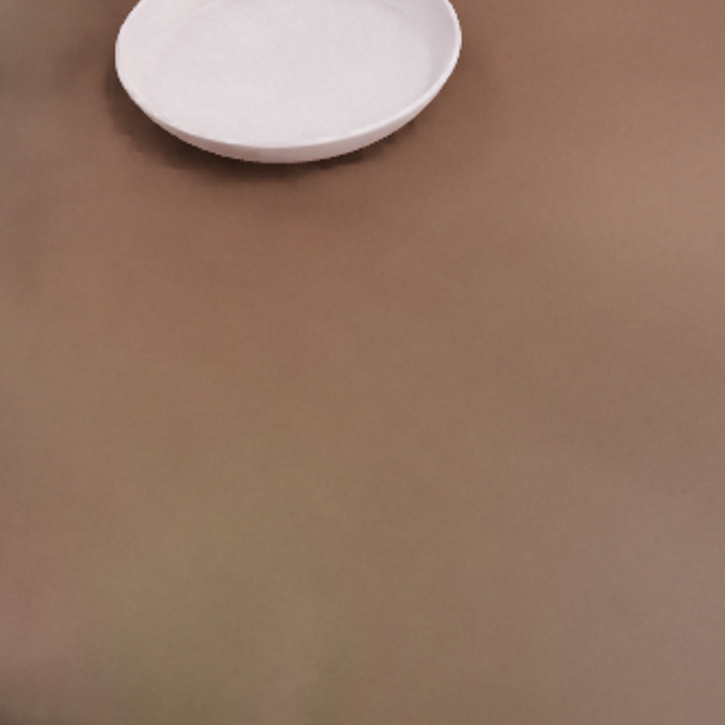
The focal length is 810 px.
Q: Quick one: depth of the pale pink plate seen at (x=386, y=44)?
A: around 43.8cm
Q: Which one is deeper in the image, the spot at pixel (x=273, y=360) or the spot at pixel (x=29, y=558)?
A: the spot at pixel (x=273, y=360)
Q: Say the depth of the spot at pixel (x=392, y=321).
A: around 33.7cm
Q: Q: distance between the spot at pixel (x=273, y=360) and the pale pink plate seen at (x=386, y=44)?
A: around 21.5cm
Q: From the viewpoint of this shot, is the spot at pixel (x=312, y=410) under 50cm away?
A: yes
